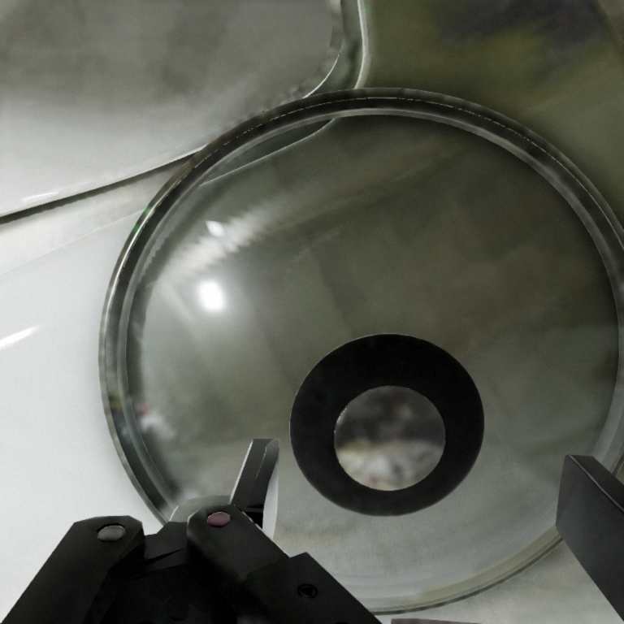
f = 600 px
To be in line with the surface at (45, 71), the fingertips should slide 13.4 cm left.
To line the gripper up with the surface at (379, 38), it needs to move 0.5 cm left.
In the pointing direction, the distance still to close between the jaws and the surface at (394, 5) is 7.6 cm.
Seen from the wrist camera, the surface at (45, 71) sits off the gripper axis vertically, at 11.8 cm up.
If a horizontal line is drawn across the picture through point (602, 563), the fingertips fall above it.
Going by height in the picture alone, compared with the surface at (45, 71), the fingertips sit lower.
